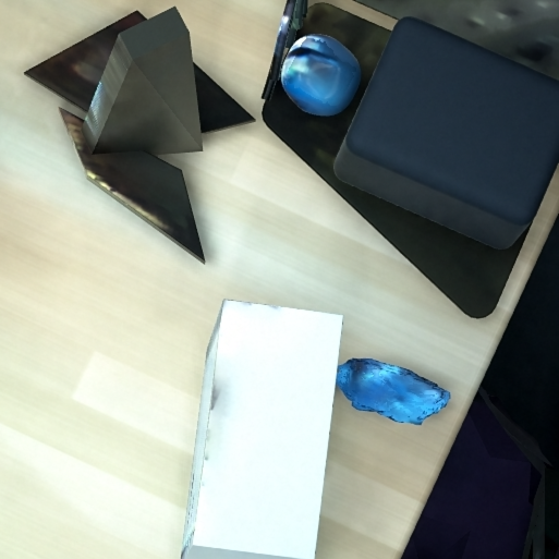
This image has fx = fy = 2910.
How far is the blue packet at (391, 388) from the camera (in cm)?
148.4
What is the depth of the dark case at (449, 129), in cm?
140.5
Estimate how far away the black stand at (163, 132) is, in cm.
150.0
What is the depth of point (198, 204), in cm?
148.8
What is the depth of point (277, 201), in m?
1.489
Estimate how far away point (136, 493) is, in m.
1.464
